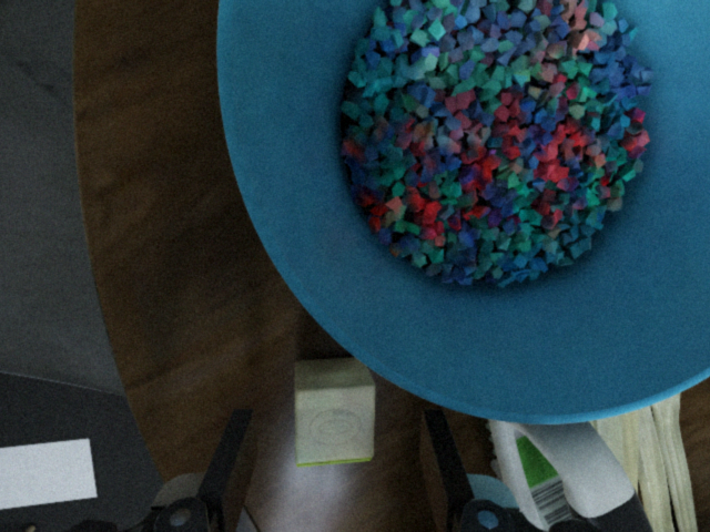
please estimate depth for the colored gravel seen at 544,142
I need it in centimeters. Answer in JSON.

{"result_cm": 13.8}

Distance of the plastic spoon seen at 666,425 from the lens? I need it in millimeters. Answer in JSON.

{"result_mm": 187}

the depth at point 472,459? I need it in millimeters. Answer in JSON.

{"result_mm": 178}

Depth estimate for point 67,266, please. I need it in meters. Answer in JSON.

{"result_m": 0.747}

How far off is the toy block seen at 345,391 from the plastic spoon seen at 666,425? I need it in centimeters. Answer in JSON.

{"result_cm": 16.7}

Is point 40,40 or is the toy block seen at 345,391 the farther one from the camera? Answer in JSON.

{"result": "point 40,40"}

